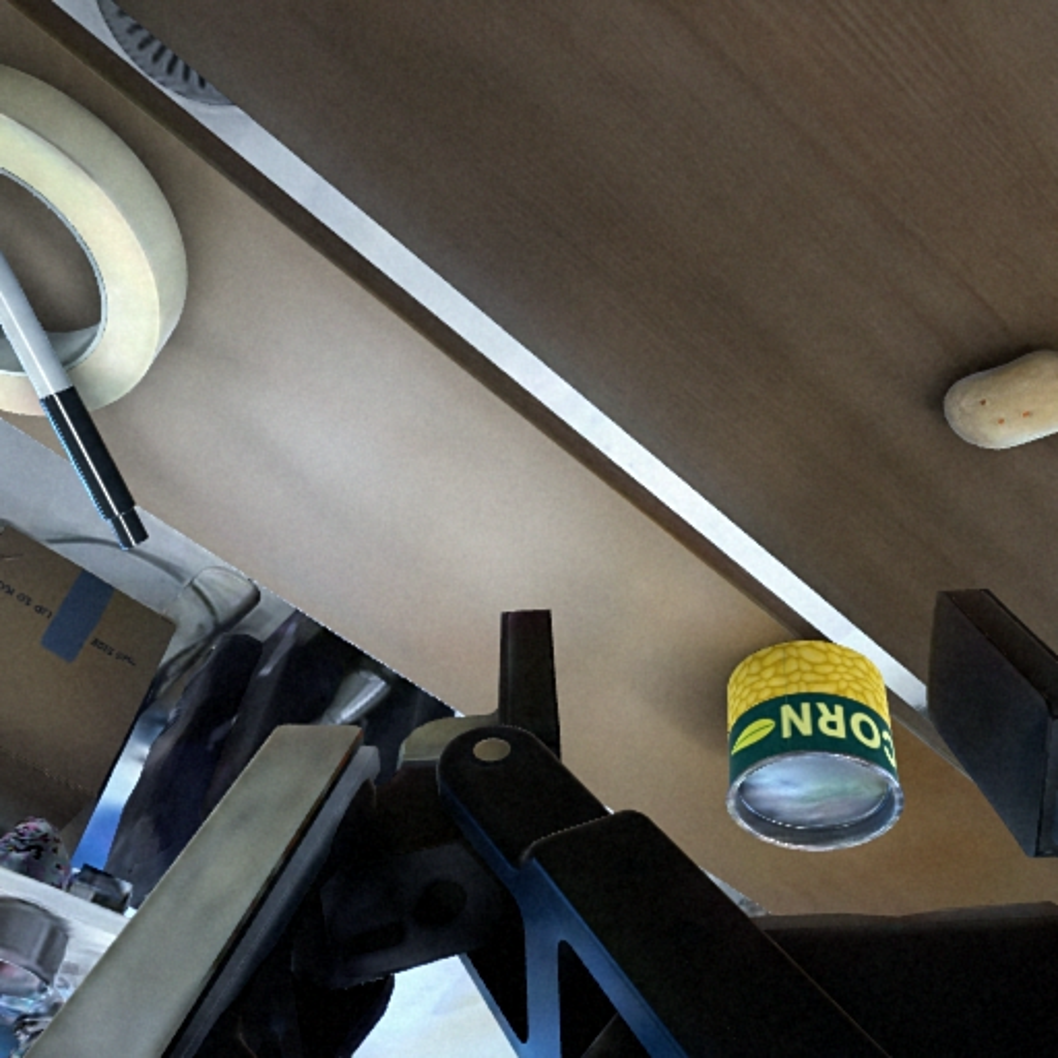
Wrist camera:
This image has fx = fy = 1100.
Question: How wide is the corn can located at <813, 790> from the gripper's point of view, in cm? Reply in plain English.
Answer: Approximately 6.1 centimetres.

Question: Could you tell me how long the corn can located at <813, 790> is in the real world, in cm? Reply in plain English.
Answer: I make the corn can located at <813, 790> about 8.5 centimetres.

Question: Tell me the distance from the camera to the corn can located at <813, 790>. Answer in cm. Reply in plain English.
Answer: 42.9 centimetres, roughly.

